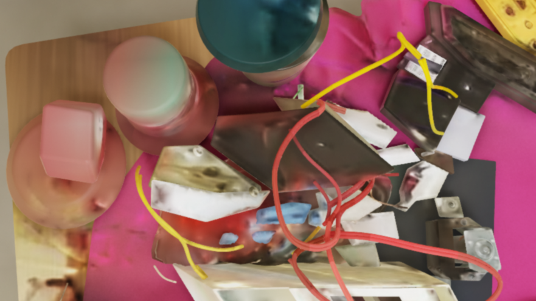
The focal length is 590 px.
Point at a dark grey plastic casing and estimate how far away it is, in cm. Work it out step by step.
Pixel: (448, 27)
Endpoints: (473, 71), (496, 33)
Apparent span = √((496 - 473)² + (71 - 33)²) = 44 px
Actual span ≈ 4.5 cm
Depth = focal length · actual span / apparent span = 590 · 4.5 / 44 = 60.3 cm
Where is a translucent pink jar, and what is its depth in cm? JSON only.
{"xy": [182, 104], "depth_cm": 53.6}
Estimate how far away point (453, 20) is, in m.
0.62
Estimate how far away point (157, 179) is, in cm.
56.0
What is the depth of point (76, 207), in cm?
59.3
